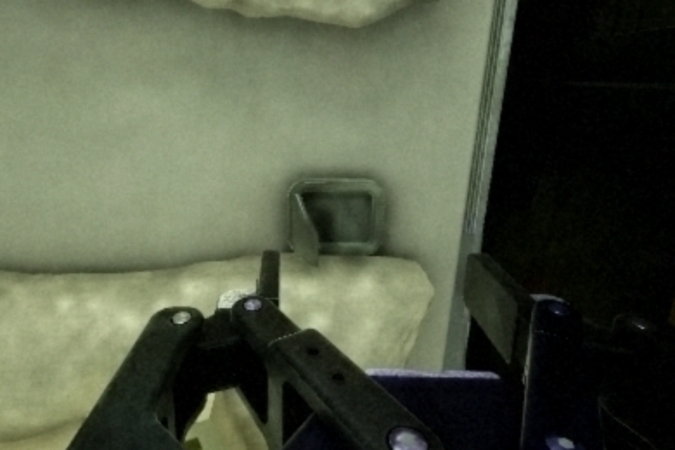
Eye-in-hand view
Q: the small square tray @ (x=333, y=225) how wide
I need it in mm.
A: 52
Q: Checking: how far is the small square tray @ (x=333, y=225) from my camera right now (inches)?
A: 9.2
